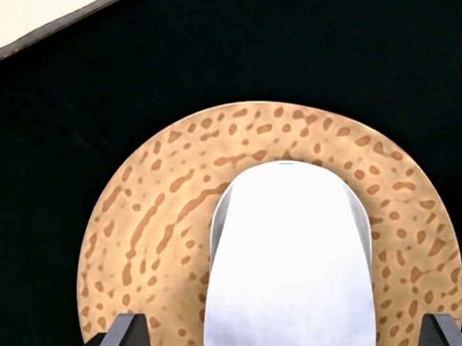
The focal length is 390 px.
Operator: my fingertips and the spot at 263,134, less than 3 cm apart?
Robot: No.
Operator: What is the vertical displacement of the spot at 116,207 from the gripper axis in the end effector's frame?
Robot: Up 2.3 cm.
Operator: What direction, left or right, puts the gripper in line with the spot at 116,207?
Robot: Left.
